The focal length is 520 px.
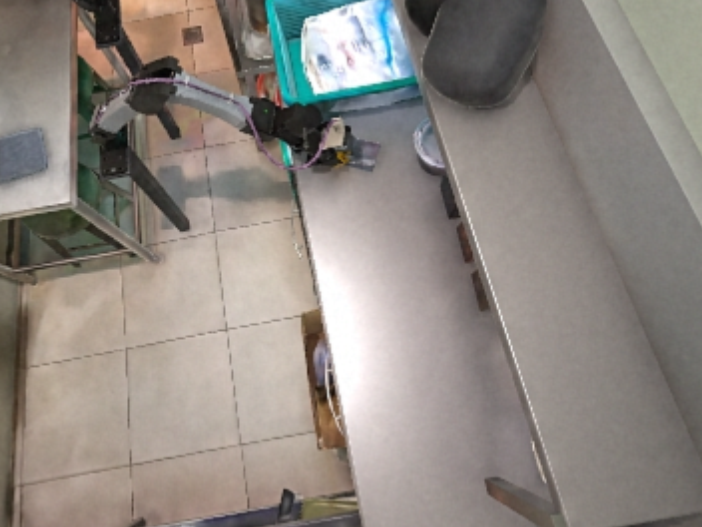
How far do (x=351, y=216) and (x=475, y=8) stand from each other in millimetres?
546

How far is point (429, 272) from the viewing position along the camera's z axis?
4.023 ft

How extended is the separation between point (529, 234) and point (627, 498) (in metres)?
0.380

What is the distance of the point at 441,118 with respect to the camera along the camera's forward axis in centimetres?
94.8

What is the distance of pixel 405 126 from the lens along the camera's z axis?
1.308 meters

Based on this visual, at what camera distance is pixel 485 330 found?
3.951 feet

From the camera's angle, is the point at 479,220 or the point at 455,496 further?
the point at 455,496

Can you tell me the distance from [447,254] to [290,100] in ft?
1.661

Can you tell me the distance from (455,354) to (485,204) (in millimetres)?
399

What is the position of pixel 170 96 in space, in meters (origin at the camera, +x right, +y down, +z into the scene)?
(-0.371, -0.342, 0.983)

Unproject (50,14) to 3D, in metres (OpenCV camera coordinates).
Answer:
(-0.935, -0.770, 1.402)

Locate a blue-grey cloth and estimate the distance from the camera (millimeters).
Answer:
(12, 152), 1285 millimeters

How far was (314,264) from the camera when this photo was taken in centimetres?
121.8

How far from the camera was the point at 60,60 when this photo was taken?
1.366 m

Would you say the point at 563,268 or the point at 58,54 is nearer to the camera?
the point at 563,268

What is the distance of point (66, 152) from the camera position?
130.2cm

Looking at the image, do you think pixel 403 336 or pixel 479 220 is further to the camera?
pixel 403 336

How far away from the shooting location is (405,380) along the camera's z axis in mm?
1172
